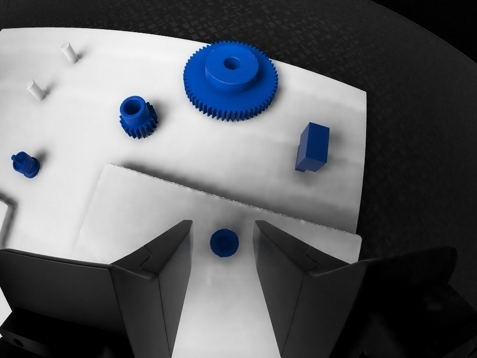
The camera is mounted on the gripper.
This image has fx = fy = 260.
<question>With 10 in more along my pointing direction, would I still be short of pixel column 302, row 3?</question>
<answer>no</answer>
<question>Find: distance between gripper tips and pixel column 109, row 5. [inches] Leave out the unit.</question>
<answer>9.5</answer>
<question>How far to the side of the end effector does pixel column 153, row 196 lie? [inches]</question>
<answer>1.4 to the left</answer>
